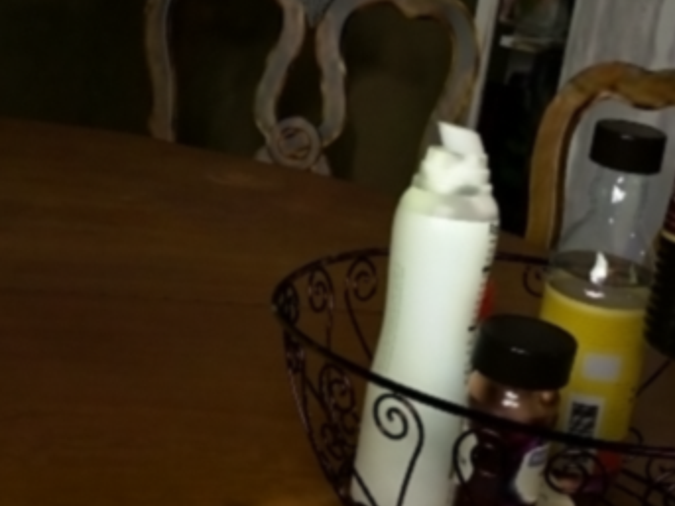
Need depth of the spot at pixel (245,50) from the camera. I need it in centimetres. 239
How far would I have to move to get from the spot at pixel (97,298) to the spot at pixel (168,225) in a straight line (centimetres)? 23
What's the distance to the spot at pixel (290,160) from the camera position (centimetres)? 207
